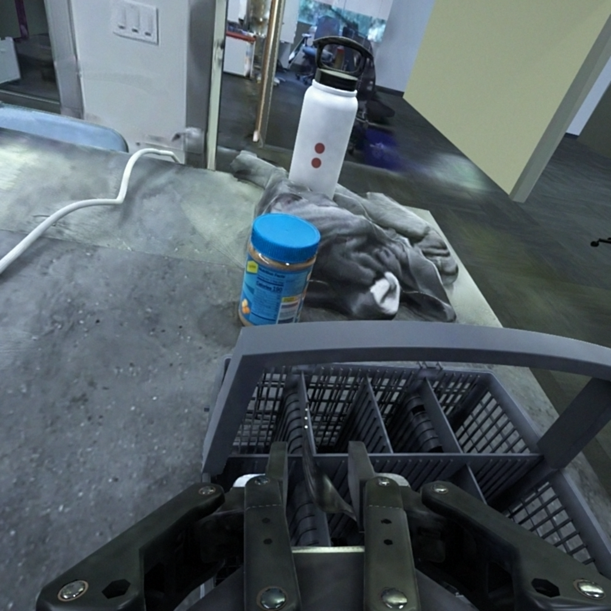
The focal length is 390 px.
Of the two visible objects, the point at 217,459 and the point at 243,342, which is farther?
the point at 217,459

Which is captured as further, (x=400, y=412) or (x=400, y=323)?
(x=400, y=412)

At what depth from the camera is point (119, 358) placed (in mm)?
394

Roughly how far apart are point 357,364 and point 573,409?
0.442ft

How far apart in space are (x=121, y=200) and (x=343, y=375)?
1.662 feet

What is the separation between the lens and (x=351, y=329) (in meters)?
0.17

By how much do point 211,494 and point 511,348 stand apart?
0.448 feet

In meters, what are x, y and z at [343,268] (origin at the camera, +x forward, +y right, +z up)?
(0.537, 0.052, 0.051)

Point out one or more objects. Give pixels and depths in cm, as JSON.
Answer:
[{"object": "white cable", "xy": [8, 257], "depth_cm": 45.5}, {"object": "white water bottle", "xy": [321, 153], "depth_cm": 67.0}, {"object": "grey cutlery box", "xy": [430, 431], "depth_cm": 28.8}]

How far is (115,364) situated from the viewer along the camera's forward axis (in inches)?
15.27

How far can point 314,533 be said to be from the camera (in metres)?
0.21

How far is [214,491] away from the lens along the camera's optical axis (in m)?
0.13

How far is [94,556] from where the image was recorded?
4.00 inches

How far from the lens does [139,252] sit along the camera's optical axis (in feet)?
1.77

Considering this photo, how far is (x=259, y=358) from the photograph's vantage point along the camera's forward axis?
155mm

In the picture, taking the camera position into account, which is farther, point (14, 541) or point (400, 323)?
point (14, 541)

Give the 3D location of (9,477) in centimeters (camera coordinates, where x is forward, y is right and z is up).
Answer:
(29.0, -21.7, -12.6)

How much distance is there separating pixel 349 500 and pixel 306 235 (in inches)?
10.07
